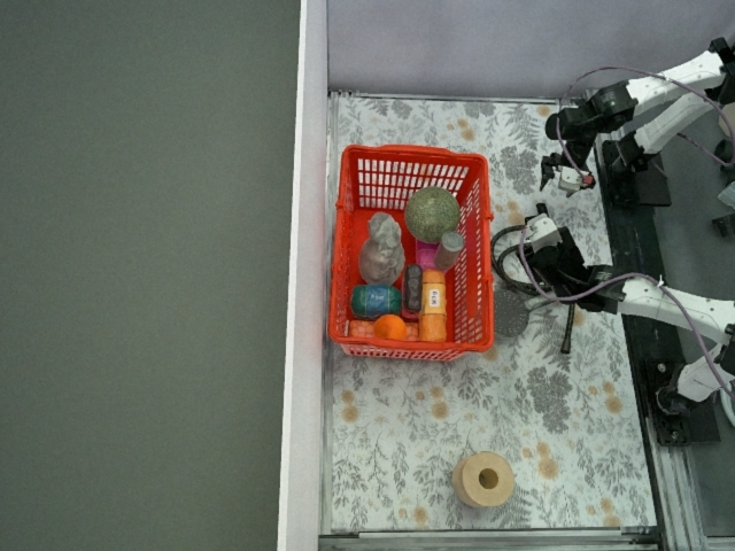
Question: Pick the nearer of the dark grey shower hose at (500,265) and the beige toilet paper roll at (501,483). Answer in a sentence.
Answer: Looking at the dark grey shower hose at (500,265) and the beige toilet paper roll at (501,483), the camera sits closer to the beige toilet paper roll.

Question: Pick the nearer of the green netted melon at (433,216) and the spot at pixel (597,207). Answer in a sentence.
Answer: Looking at the green netted melon at (433,216) and the spot at pixel (597,207), the camera sits closer to the green netted melon at (433,216).

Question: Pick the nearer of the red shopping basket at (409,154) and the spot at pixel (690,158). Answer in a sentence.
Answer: Looking at the red shopping basket at (409,154) and the spot at pixel (690,158), the camera sits closer to the red shopping basket at (409,154).

